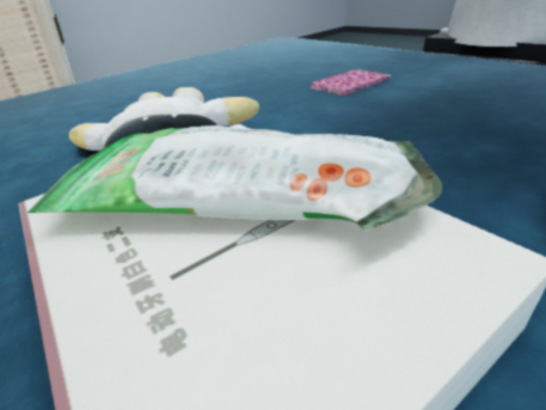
Looking at point column 23, row 380 and point column 443, row 193, the one further back is point column 443, row 193.
Out of point column 255, row 197 and point column 473, row 48, the one further from the camera is point column 473, row 48.
The distance between the camera and point column 171, row 409 comes out to 4 inches.
The depth of point column 218, row 385 is 4 inches.
